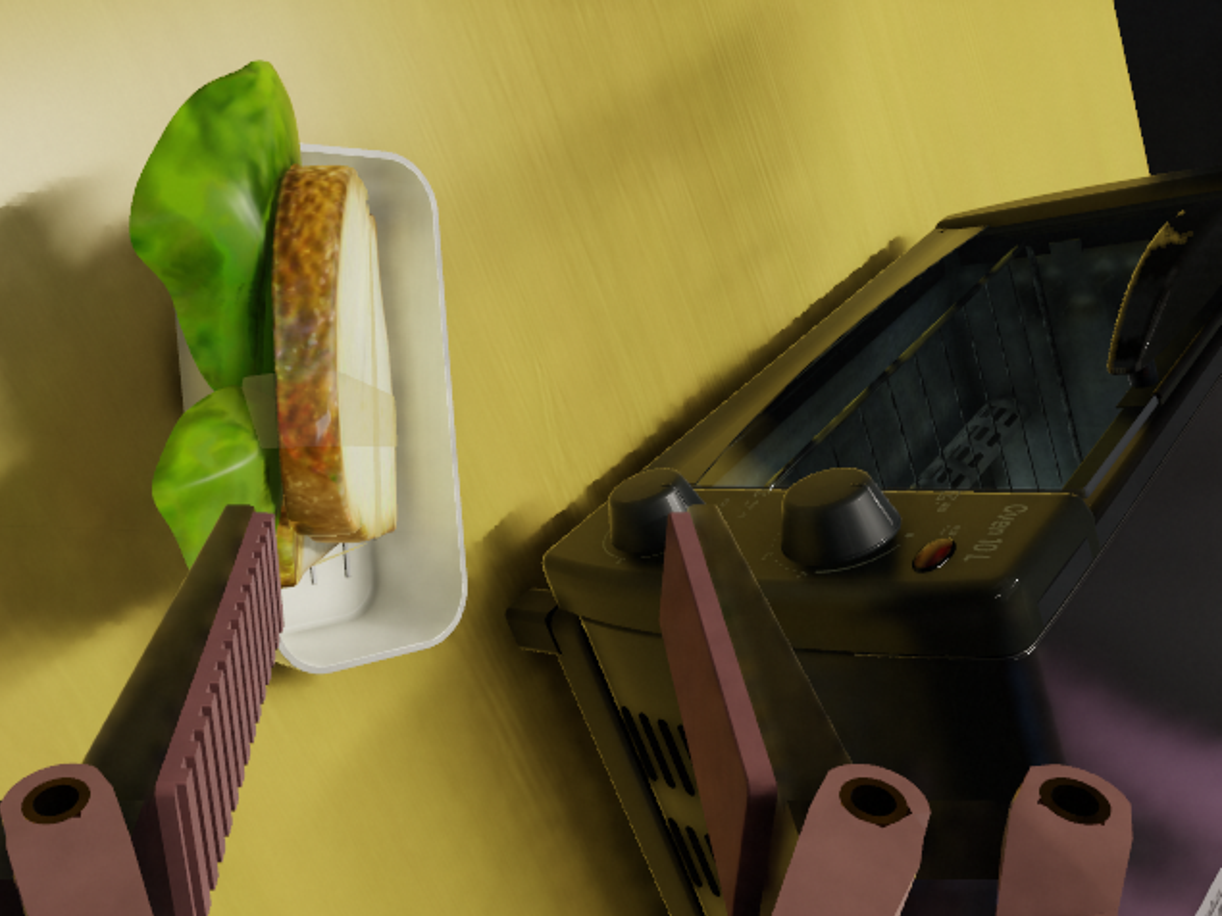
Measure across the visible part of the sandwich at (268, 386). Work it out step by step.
True span ≈ 12.3 cm
Edges: (240, 69), (286, 588)
Apparent span = √((286 - 240)² + (588 - 69)²) = 521 px
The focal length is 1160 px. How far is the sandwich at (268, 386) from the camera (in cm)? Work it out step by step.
Distance from the camera = focal length × true span / apparent span = 1160 × 12.3 / 521 = 27.4 cm
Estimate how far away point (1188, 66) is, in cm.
110.5
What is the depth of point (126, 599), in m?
0.36
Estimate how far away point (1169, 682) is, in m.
0.37
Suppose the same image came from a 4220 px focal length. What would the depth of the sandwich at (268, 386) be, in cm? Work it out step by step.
Distance from the camera = focal length × true span / apparent span = 4220 × 12.3 / 521 = 99.6 cm
